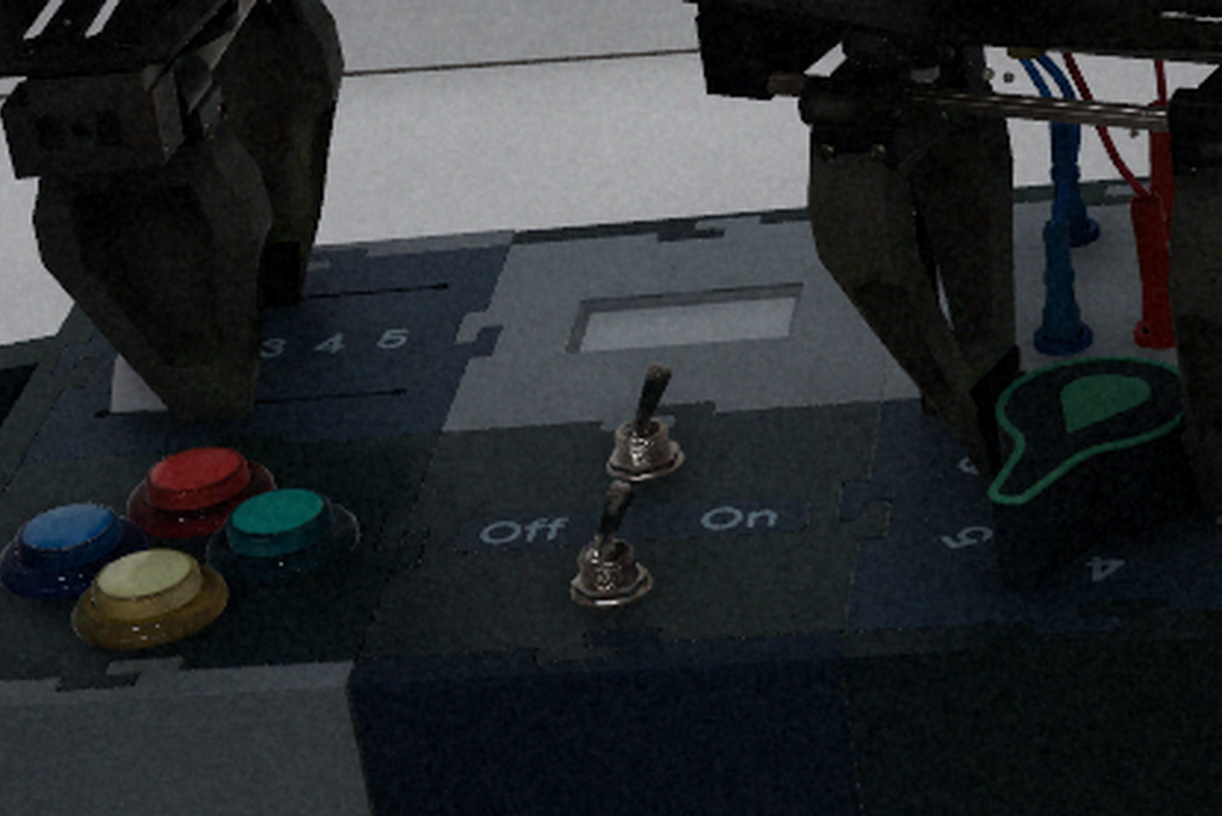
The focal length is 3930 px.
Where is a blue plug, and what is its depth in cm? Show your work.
Pixel: (1061, 269)
Endpoints: (1061, 223), (1061, 338)
Span in pixels = 338 - 223 = 115 px
True span ~ 2.6 cm
Depth = focal length * true span / span in pixels = 3930 * 2.6 / 115 = 88.9 cm
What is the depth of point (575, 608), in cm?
80.3
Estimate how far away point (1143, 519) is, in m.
0.789
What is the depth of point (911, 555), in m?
0.799
